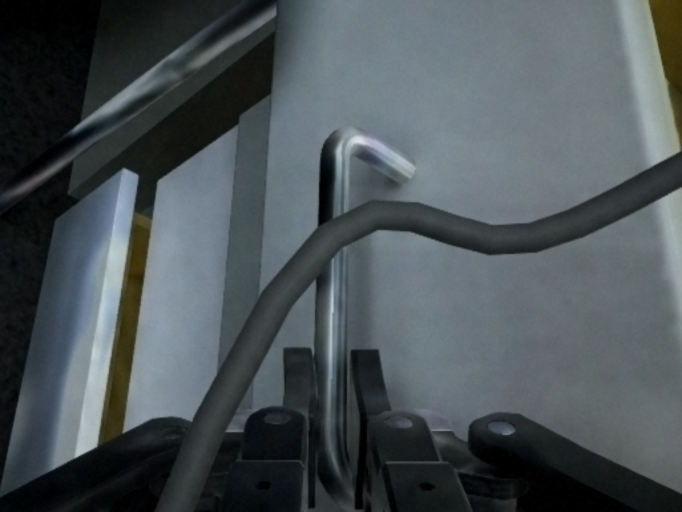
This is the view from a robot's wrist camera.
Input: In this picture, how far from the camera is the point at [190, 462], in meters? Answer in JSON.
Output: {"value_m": 0.092}
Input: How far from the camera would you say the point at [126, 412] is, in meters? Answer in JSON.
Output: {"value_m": 0.717}
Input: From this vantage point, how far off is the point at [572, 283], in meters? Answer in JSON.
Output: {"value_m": 0.193}
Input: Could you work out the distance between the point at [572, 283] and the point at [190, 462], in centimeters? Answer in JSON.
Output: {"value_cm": 12.5}
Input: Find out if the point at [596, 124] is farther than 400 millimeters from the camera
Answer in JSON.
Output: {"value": false}
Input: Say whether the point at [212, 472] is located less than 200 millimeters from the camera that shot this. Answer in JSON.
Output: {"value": true}
